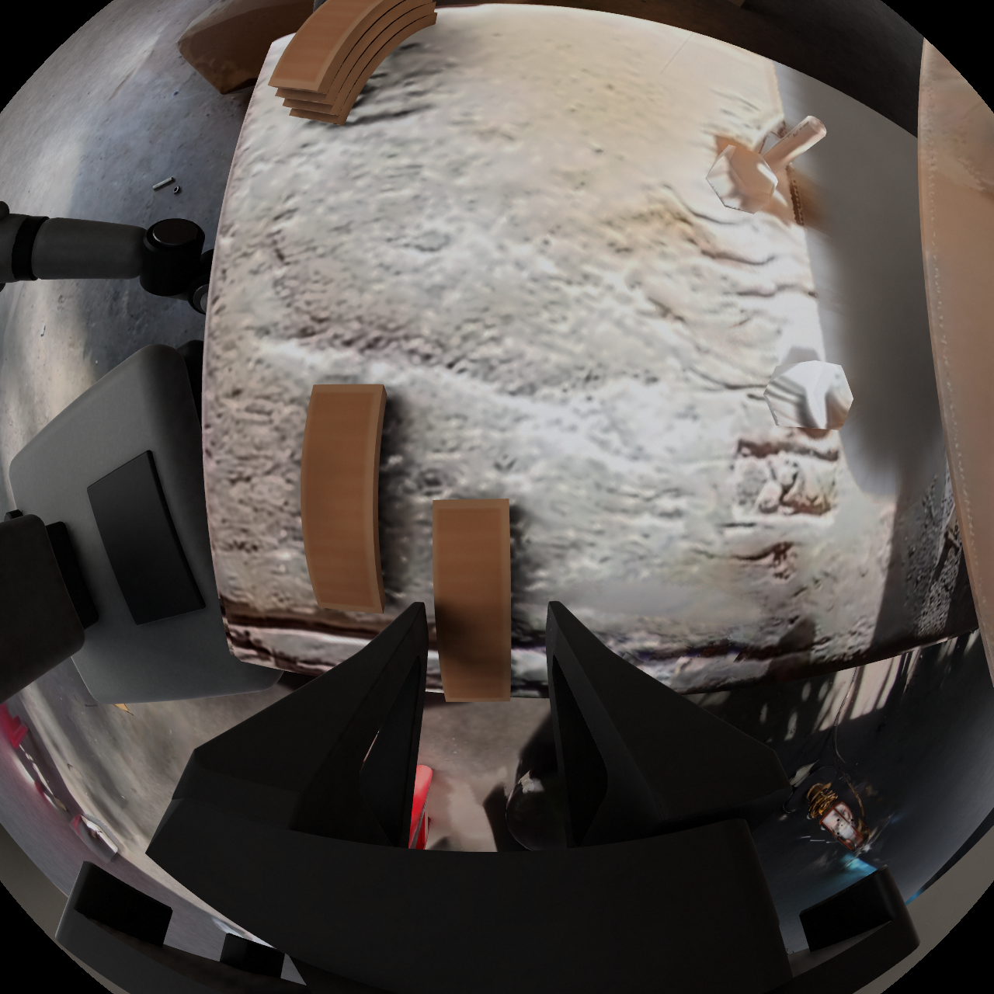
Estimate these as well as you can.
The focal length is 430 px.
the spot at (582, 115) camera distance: 10.2cm.
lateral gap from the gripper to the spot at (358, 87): Left by 4.2cm.
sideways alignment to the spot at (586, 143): Right by 3.2cm.
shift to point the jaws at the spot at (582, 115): Right by 3.2cm, up by 15.0cm.
